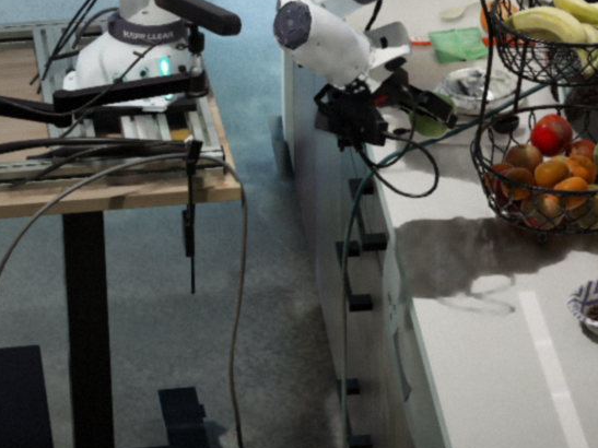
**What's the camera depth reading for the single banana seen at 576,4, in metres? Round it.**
From the viewpoint of this photo, the single banana seen at 576,4 is 4.4 m away.

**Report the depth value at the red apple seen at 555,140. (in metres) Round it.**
The camera sees the red apple seen at 555,140 at a depth of 4.6 m.

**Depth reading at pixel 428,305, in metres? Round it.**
The distance between the lens and pixel 428,305 is 4.3 m.

